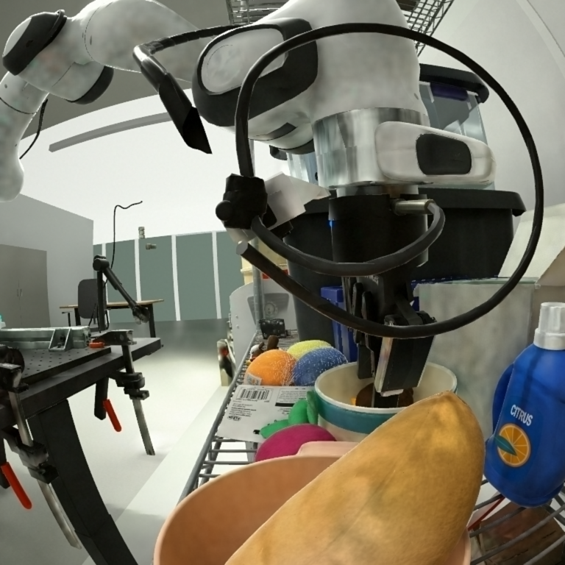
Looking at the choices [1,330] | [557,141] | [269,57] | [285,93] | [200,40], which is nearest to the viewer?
[269,57]

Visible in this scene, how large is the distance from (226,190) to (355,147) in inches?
3.64

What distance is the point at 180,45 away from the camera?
24.5 cm

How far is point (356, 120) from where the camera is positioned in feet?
0.48

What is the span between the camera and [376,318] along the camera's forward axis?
199 mm

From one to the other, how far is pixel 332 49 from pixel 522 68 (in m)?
1.25

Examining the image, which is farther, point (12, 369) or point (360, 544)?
point (12, 369)

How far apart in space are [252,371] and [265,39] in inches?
12.68

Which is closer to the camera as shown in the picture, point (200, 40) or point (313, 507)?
point (313, 507)

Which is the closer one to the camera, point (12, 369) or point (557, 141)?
point (12, 369)

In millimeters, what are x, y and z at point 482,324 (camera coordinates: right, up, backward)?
(158, -33, -186)

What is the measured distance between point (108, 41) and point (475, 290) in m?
0.45

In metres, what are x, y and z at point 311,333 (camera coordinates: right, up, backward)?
(0.050, -0.089, -0.490)

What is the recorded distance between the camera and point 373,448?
0.08m

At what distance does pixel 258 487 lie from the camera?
0.13 meters

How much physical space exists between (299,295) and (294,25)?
17.4cm

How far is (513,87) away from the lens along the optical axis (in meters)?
0.70

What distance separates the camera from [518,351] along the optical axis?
153mm

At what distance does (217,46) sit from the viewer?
153mm

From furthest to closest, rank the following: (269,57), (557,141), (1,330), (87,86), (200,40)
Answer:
(557,141) > (1,330) > (87,86) > (200,40) > (269,57)

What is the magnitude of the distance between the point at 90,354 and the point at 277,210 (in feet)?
1.50

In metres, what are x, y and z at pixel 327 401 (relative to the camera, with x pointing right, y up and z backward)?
(0.033, -0.089, -0.201)

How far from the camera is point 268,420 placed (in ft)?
0.86
